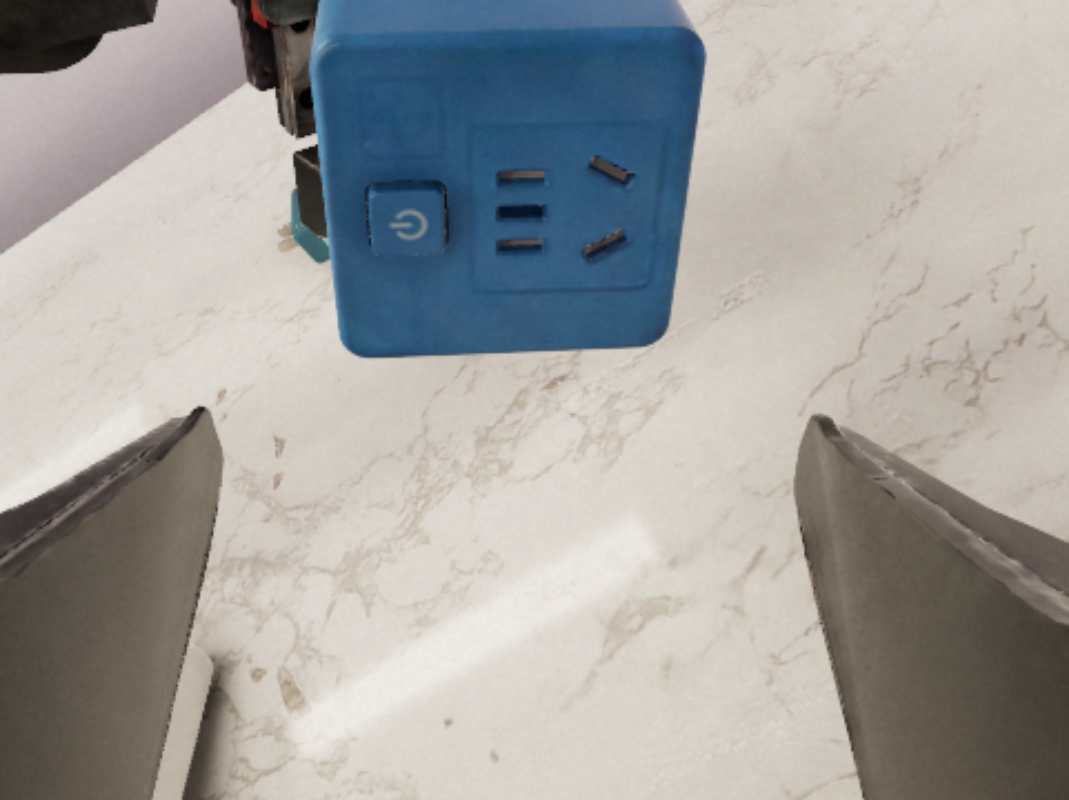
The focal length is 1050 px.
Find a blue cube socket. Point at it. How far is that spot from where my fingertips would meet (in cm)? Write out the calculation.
Where the fingertips would meet: at (501, 410), depth ≈ 14.6 cm
Blue cube socket: at (532, 241), depth ≈ 17.9 cm
Forward = object depth - fingertip depth = 17.9 - 14.6 = 3.3 cm
Right of the fingertips ≈ 0.6 cm
Down from the fingertips ≈ -2.8 cm
Total distance = √(forward² + right² + down²) = √(3.3² + 0.6² + (-2.8)²) = 4.4 cm
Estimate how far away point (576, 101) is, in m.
0.161
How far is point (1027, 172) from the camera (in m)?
0.365
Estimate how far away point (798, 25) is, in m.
0.470
